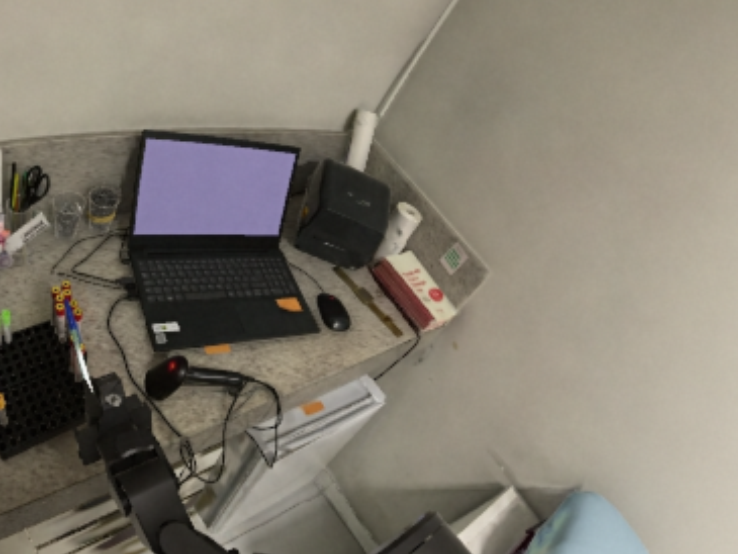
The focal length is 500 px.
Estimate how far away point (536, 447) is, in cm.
121.2
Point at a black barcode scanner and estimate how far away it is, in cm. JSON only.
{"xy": [156, 379], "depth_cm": 73.7}
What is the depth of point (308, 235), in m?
1.15
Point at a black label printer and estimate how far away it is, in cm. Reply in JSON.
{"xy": [348, 215], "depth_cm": 110.7}
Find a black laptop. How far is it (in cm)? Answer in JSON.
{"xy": [209, 187], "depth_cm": 94.9}
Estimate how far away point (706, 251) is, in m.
0.88
